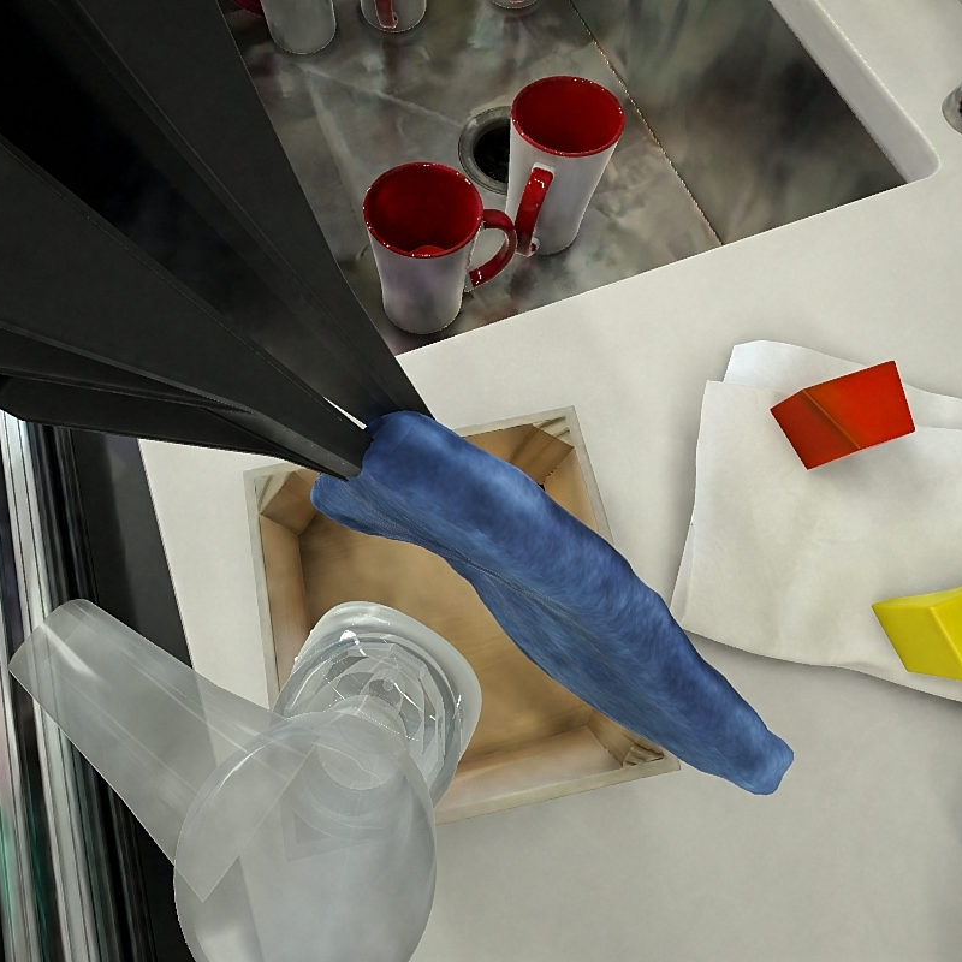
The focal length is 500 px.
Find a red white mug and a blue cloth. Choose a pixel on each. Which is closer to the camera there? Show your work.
Red white mug: pixel (420, 306), depth ≈ 41.7 cm
Blue cloth: pixel (648, 690), depth ≈ 10.4 cm
Compare the depths: 10.4 < 41.7
Closer: blue cloth
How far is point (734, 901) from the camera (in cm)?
20.6
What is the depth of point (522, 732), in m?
0.218
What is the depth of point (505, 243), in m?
0.423
